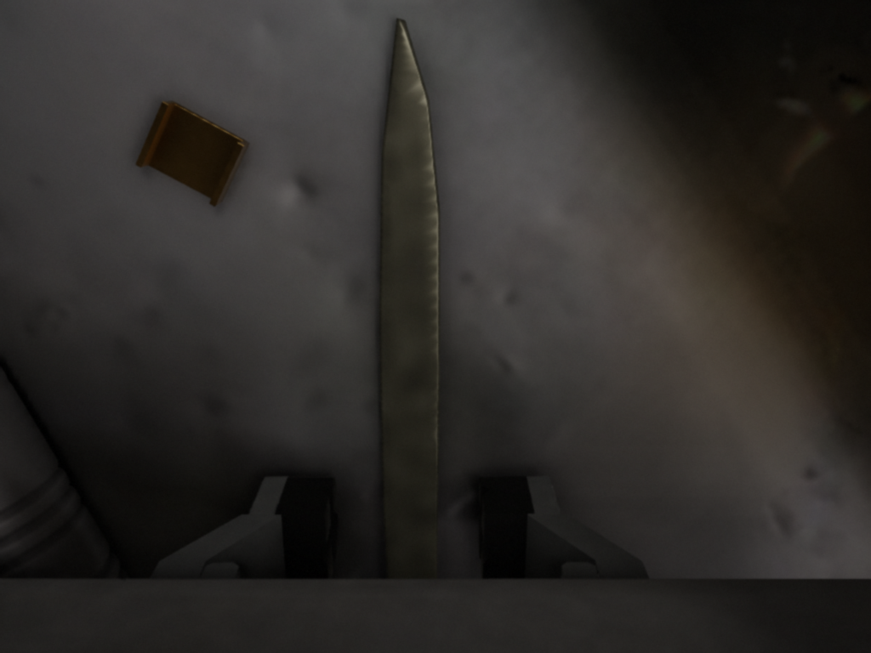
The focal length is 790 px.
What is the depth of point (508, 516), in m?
0.148
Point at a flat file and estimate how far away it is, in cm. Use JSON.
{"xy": [417, 398], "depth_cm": 16.1}
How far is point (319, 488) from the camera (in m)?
0.157
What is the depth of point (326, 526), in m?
0.150
